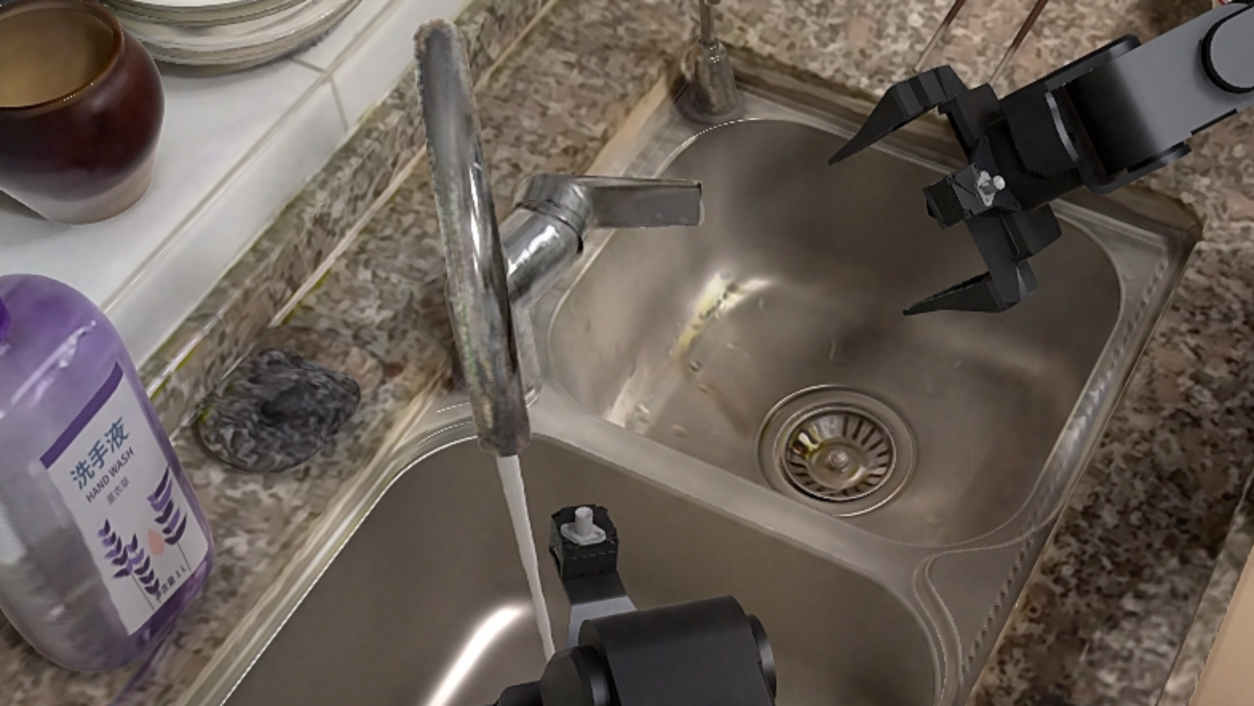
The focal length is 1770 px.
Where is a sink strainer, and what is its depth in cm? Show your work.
Location: (842, 446)
Endpoints: (781, 452), (896, 452)
Apparent span = 896 - 781 = 115 px
Physical span ≈ 8.2 cm
Distance = focal length * physical span / apparent span = 1770 * 8.2 / 115 = 126.2 cm
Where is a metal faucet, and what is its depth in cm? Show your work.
Location: (670, 197)
Endpoints: (513, 198), (702, 207)
Apparent span = sqrt((702 - 513)^2 + (207 - 198)^2) = 189 px
Physical span ≈ 11.3 cm
Distance = focal length * physical span / apparent span = 1770 * 11.3 / 189 = 105.8 cm
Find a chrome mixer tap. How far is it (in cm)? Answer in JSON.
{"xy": [523, 262], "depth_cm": 101.6}
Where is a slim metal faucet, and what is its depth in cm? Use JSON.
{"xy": [713, 72], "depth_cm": 120.1}
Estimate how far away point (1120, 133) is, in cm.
97.9
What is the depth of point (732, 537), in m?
1.055
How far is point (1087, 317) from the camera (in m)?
1.207
